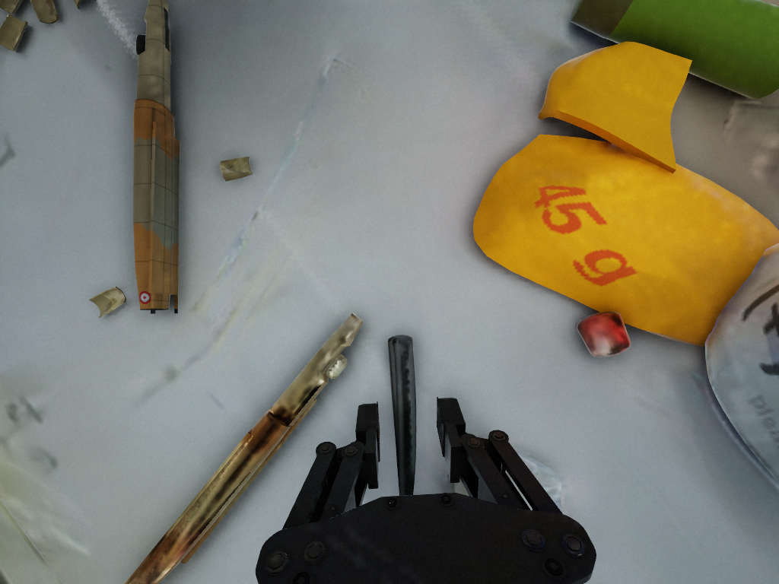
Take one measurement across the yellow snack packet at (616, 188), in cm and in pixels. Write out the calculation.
Actual size ≈ 12.1 cm
Edges: (540, 134), (744, 281)
Apparent size = √((744 − 540)² + (281 − 134)²) = 251 px
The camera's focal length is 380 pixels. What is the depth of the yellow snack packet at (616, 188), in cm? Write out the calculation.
Distance from the camera = focal length × actual size ÷ apparent size = 380 × 12.1 ÷ 251 = 18.3 cm
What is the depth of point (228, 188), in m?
0.204
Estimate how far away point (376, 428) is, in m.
0.152
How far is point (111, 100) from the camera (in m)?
0.207
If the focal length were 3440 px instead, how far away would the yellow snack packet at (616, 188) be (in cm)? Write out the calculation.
Distance from the camera = focal length × actual size ÷ apparent size = 3440 × 12.1 ÷ 251 = 165.8 cm
